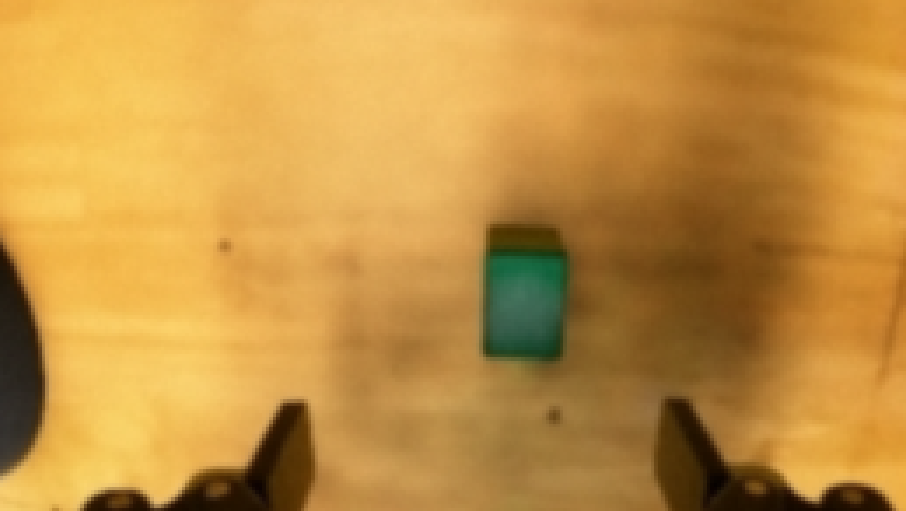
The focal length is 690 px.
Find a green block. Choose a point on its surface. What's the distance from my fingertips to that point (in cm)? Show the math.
Where the fingertips would meet: at (484, 412), depth ≈ 17.8 cm
Green block: at (526, 323), depth ≈ 21.8 cm
Ahead = object depth - fingertip depth = 21.8 - 17.8 = 4.0 cm
Right of the fingertips ≈ 1.4 cm
Down from the fingertips ≈ -2.3 cm
Straight-line distance = √(ahead² + right² + down²) = √(4.0² + 1.4² + (-2.3)²) = 4.8 cm
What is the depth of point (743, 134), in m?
0.230
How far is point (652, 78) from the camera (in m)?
0.225
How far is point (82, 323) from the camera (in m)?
0.266
